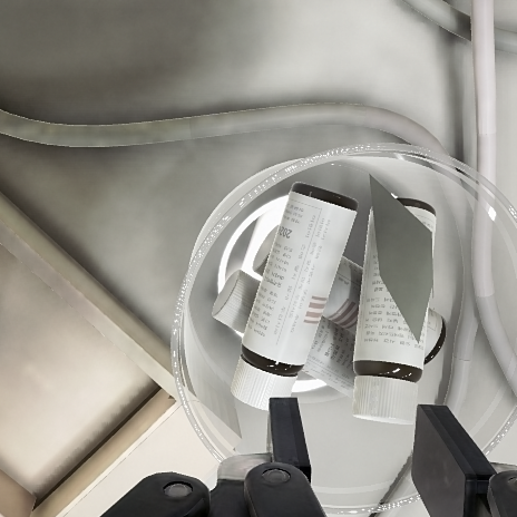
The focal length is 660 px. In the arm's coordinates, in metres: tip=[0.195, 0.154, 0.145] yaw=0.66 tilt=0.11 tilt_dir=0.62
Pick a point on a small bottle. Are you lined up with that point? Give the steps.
Small bottle: at (381, 351)
Going straight down, the gripper lands at: (307, 354)
Gap right in the image: about 0.024 m
Gap up in the image: about 0.004 m
Image right, in the arm's axes = (cos(yaw), sin(yaw)) = (cos(0.66), sin(0.66)) = (0.790, 0.613)
Image up, in the arm's axes = (-sin(yaw), cos(yaw)) = (-0.613, 0.790)
Move = gap right * image right + gap up * image up = 0.024 * (0.790, 0.613) + 0.004 * (-0.613, 0.790) = (0.017, 0.018) m
Goal = tip + move = (0.195, 0.154) + (0.017, 0.018) = (0.212, 0.172) m
Distance to move = sqrt(0.017^2 + 0.018^2) = 0.025 m
Lined up (within 0.02 m)? 0.025 >= 0.02, so no
